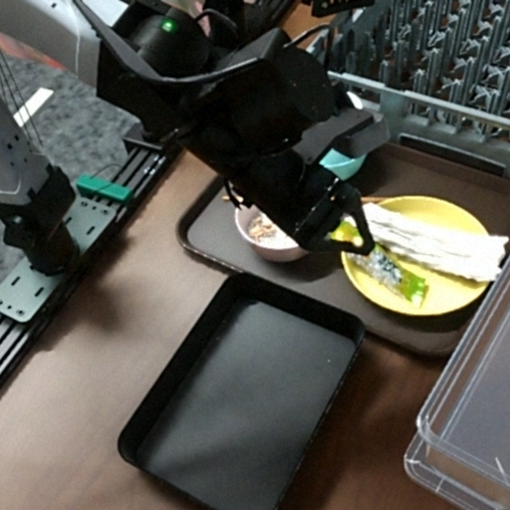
How far apart are the green snack wrapper at (373, 264) and the white napkin at (424, 244) in real space, point to point in millimeters?
70 millimeters
How much length does the black bin at (186, 437) have in millimeters?
267 millimeters
Before I do anything, I need to know how wide the black bin at (186, 437) is. Report lengths in millimeters.
184 millimeters
Find the distance between the white napkin at (424, 244) and the camera. Report lengths in millimeters.
792 millimeters
